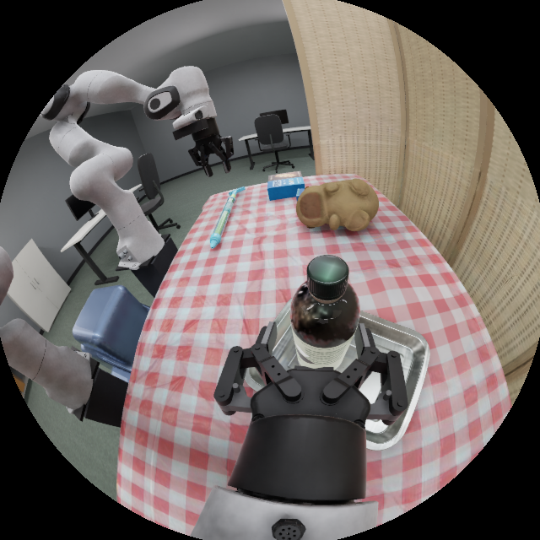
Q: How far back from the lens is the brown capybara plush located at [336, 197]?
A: 389 millimeters.
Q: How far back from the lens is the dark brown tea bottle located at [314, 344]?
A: 147 millimeters.
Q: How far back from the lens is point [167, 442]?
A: 183 millimeters.
